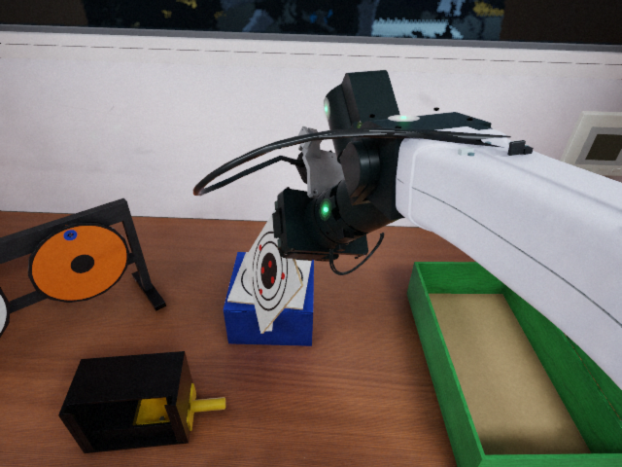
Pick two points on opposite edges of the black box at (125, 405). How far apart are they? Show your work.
Real span ≈ 12.4 cm
Opposite edges: (122, 356), (129, 449)
Apparent span = √((129 - 122)² + (449 - 356)²) = 93 px
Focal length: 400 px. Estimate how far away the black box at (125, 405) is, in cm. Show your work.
Depth = focal length × real span / apparent span = 400 × 12.4 / 93 = 53.3 cm
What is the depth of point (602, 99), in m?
0.759
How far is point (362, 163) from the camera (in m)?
0.261
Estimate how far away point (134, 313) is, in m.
0.718
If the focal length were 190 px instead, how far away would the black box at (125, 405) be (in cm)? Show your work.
Depth = focal length × real span / apparent span = 190 × 12.4 / 93 = 25.3 cm
